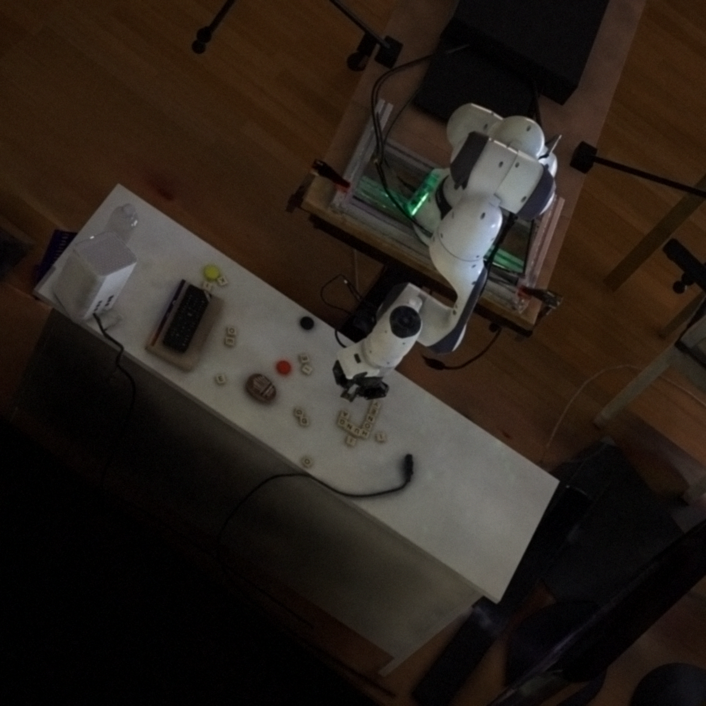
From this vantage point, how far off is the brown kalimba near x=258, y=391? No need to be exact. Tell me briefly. Roughly 3.8 m from the viewpoint.
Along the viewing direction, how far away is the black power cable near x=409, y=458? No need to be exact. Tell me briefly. It's roughly 3.9 m from the lens.
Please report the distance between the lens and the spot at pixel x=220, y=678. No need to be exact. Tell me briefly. Approximately 4.2 m.
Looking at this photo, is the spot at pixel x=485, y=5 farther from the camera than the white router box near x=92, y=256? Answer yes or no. yes
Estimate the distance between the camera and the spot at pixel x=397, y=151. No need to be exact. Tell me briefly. 4.1 m or so.
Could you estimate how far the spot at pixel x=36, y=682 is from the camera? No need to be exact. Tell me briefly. 4.0 m.
